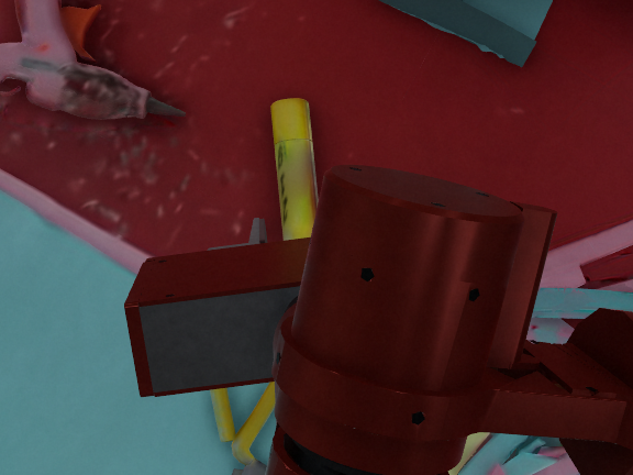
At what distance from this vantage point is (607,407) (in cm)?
25.7

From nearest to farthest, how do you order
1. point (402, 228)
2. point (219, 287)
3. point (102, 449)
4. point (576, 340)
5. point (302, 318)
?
point (402, 228) < point (302, 318) < point (576, 340) < point (219, 287) < point (102, 449)

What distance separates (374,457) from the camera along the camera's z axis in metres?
0.237

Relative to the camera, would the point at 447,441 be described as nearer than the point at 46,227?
Yes

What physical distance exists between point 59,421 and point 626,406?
0.409 metres

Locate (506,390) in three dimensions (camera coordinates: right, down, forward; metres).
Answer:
(0.049, 0.040, 0.247)

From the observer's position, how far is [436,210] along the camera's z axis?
22.4cm

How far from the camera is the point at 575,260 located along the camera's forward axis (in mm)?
599

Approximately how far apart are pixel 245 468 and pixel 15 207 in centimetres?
21.8

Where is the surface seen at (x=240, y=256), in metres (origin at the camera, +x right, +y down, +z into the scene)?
(-0.036, 0.009, 0.441)

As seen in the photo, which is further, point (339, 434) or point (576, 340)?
point (576, 340)

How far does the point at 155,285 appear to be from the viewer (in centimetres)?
41.1

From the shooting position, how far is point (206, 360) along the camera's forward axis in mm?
397

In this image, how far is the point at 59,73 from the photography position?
22.77 inches

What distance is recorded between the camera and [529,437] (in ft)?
1.885

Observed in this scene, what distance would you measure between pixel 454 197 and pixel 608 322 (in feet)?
0.234

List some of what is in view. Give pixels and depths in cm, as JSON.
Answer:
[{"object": "pink sheet", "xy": [92, 232], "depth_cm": 59.5}, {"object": "pink glue gun", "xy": [35, 63], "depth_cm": 57.8}]

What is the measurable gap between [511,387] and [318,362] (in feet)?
0.174
